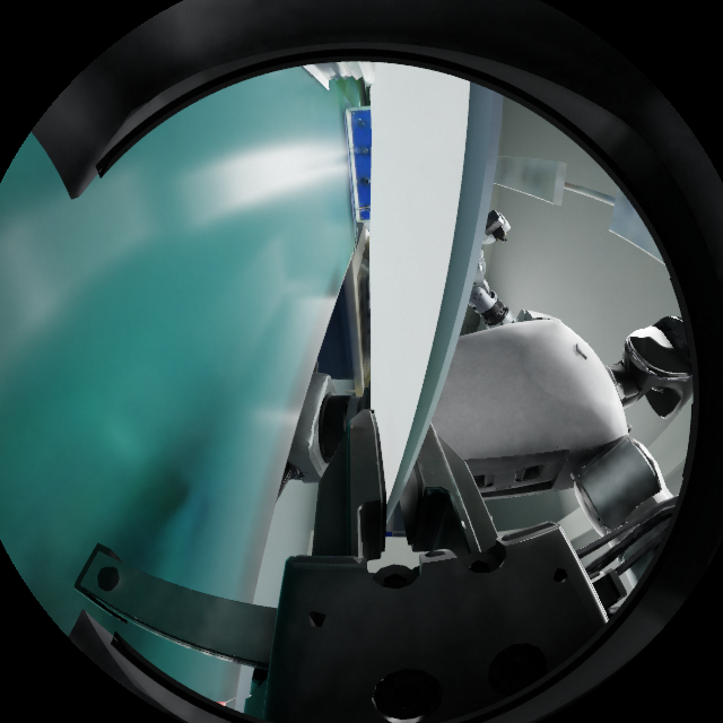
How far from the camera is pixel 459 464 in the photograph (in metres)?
0.07

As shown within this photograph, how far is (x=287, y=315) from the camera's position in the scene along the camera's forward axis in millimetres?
209

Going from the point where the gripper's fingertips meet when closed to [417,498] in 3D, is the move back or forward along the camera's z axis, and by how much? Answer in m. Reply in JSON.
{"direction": "back", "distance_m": 0.052}

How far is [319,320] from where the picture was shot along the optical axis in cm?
30.7

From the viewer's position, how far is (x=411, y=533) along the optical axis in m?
0.06

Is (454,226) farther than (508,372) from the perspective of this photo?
No

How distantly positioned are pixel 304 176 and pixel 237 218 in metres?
0.14

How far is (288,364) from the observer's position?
21.5 centimetres

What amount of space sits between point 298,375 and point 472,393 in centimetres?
16.3

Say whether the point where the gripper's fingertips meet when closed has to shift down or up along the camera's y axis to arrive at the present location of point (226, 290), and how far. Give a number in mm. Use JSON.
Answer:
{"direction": "up", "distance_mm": 55}

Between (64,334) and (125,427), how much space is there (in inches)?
1.38

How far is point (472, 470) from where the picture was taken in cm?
22.6

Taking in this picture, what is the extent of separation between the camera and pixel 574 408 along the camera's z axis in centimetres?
19.4

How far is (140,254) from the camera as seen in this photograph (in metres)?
0.07

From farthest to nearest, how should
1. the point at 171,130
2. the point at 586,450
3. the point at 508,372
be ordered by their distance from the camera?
the point at 508,372
the point at 586,450
the point at 171,130

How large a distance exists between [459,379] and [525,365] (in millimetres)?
70

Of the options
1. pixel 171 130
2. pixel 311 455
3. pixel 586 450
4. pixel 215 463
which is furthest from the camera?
pixel 311 455

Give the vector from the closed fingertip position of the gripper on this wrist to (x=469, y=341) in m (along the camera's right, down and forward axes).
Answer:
(0.119, -0.043, 0.204)

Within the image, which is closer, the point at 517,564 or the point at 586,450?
the point at 517,564

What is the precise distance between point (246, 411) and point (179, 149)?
136 millimetres

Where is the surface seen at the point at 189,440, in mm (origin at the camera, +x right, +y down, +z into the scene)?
(-70, 32, 95)

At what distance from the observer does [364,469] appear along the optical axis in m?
0.06

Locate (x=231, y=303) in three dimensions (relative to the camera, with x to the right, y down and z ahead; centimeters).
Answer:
(-6.6, -2.9, 12.8)

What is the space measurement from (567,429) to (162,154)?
312mm

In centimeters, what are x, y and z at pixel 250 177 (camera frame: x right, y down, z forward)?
(-6.5, -10.6, 12.8)

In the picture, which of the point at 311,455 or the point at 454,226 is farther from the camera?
the point at 311,455

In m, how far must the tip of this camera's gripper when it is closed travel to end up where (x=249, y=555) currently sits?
0.13
